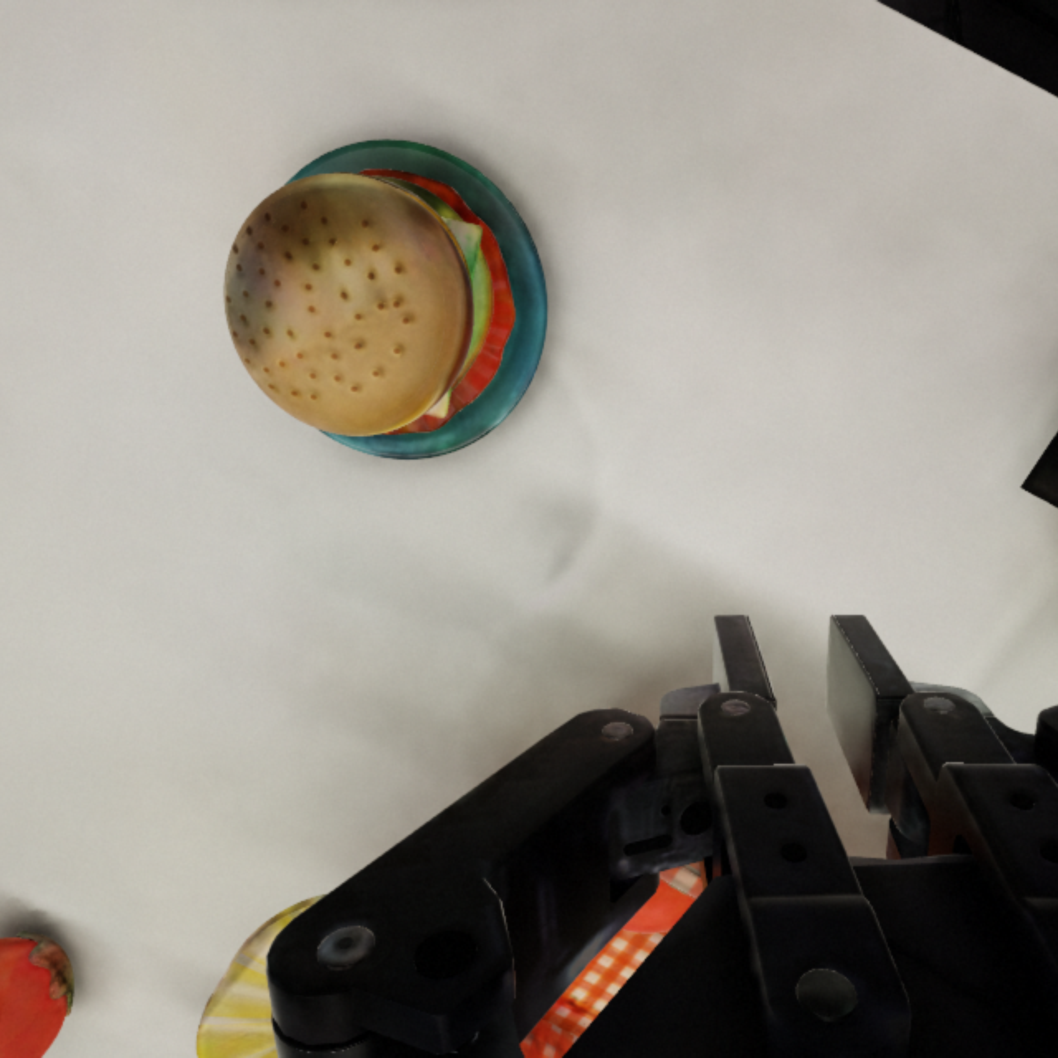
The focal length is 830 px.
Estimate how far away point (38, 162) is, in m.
0.274
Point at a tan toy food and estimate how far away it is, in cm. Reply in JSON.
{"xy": [326, 283], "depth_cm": 21.0}
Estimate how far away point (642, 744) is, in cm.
11.4
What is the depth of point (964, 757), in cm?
11.0
